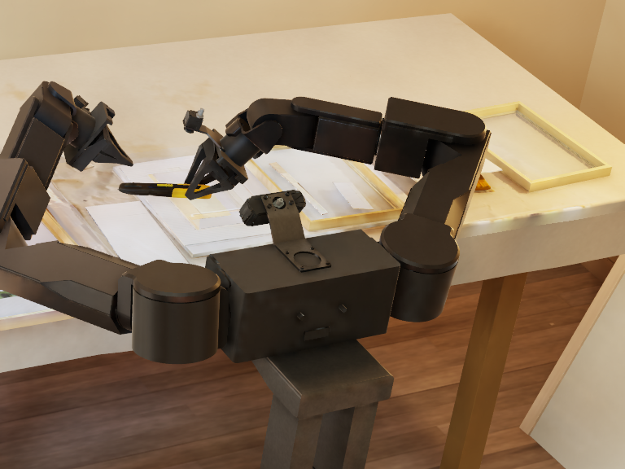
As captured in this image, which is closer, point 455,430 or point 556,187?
point 556,187

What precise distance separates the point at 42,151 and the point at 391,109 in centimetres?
57.5

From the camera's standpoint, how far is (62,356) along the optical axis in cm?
327.2

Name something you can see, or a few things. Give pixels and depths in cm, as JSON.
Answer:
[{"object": "small white card", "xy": [354, 195], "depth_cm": 360.3}, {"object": "off-white strip", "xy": [312, 202], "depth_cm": 356.3}]

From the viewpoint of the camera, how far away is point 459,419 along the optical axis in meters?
4.23

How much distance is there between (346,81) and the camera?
4.06m

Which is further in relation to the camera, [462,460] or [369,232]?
[462,460]

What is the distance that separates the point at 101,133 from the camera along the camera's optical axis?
324.8 cm

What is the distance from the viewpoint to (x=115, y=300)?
9.206 feet

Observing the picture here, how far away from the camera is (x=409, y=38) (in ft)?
14.07

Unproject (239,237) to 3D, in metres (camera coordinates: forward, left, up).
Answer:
(3.433, 0.124, -0.005)

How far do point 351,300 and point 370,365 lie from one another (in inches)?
3.84

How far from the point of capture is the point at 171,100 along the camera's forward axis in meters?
3.86

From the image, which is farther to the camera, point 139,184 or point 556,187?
point 556,187

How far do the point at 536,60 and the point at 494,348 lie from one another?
117.3 centimetres

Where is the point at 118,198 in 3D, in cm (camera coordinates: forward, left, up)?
(350.3, 33.7, 6.3)

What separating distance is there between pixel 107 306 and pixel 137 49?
4.313 feet

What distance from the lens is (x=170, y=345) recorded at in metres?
2.75
